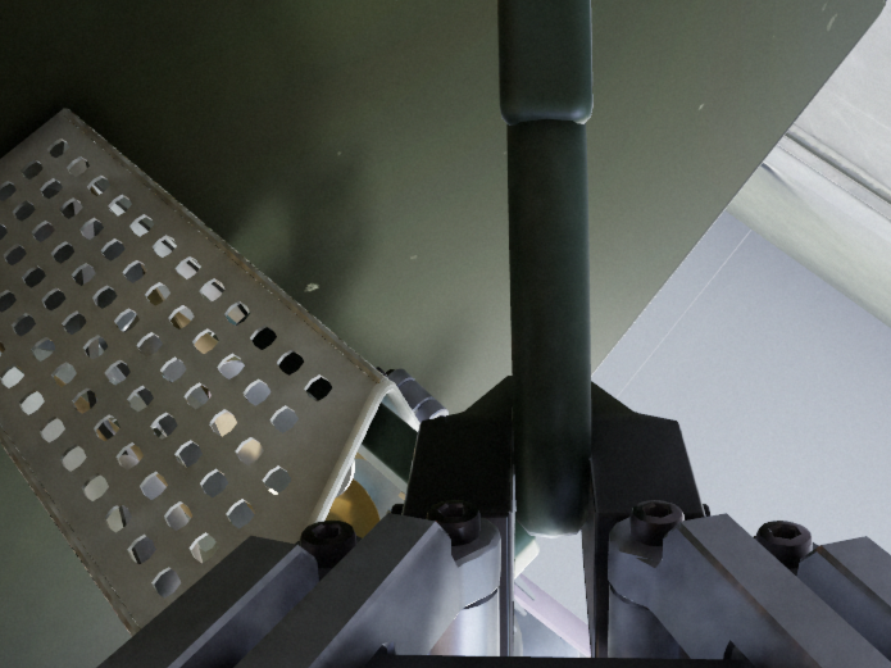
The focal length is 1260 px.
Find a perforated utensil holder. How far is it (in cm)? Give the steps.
Location: (326, 441)
Edge pixels: (11, 459), (254, 265)
Apparent span = sqrt((254 - 11)^2 + (459 - 265)^2) = 311 px
Actual span: about 6.9 cm
Depth = focal length * actual span / apparent span = 1260 * 6.9 / 311 = 28.0 cm
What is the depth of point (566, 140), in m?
0.146
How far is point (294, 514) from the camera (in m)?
0.261
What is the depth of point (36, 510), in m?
0.432
